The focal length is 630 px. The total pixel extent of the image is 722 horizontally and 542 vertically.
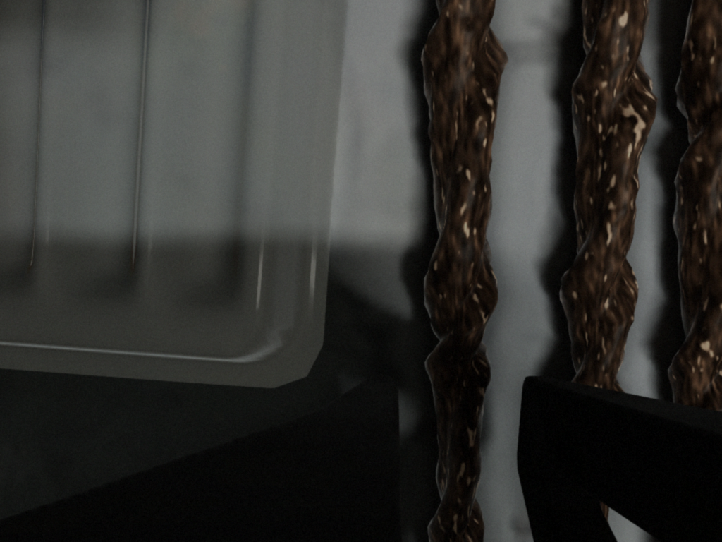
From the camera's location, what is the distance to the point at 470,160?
8.6 cm

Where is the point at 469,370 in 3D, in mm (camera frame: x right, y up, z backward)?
(16, -15, -92)

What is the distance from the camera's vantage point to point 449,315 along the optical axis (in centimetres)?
9.1

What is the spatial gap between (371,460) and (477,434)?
61 millimetres

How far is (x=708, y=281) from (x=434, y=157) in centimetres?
4.3

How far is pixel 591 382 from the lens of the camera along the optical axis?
0.090 m

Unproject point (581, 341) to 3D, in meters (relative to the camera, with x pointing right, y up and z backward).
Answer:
(0.033, -0.010, -0.093)

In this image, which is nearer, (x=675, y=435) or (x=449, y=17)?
(x=675, y=435)

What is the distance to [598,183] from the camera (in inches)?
3.51

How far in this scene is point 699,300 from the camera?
0.092m

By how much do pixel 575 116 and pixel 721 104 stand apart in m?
0.020

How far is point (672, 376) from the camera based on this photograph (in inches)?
3.73

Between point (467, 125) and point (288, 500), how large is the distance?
70 millimetres

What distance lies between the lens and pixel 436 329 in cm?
9.3

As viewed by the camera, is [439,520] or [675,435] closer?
[675,435]

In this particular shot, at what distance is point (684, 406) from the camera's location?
55mm

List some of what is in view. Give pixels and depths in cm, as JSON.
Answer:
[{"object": "brown twisted stick", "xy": [610, 73], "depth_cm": 8.7}]

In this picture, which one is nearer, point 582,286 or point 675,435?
point 675,435
